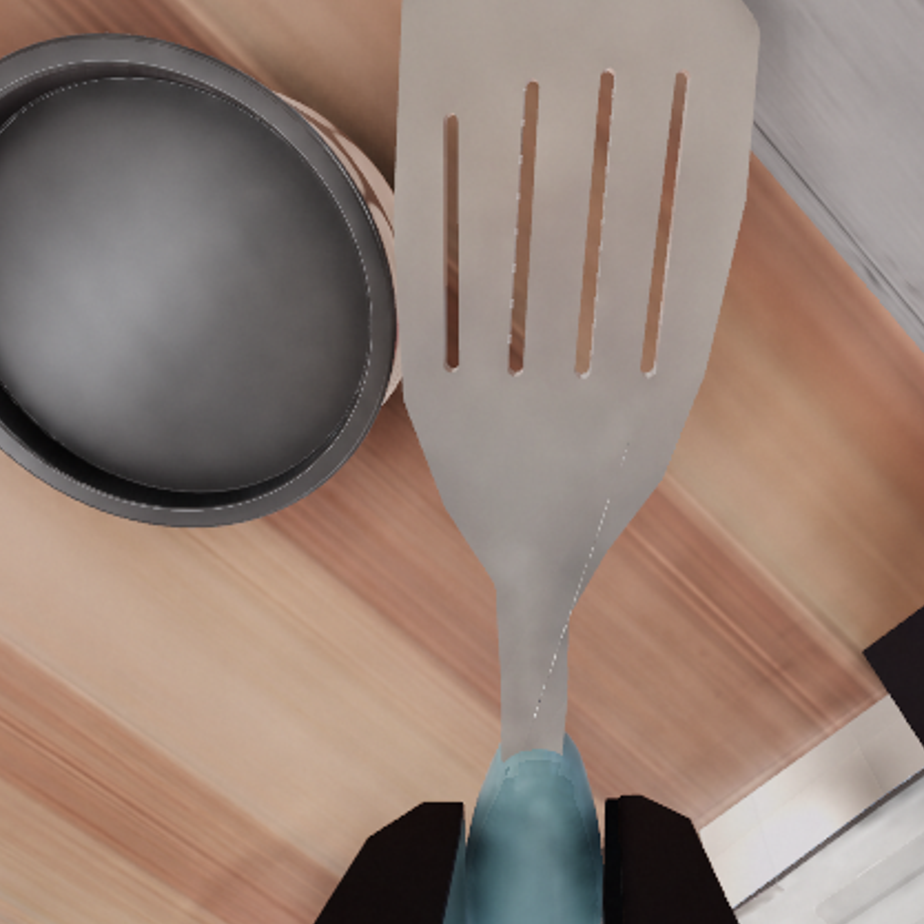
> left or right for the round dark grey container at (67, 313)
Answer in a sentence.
I'd say left.
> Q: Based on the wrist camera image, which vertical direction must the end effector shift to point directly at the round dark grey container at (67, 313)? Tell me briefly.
Up, in the camera frame.
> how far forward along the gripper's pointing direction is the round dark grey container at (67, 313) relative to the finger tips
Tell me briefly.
2.6 cm ahead.
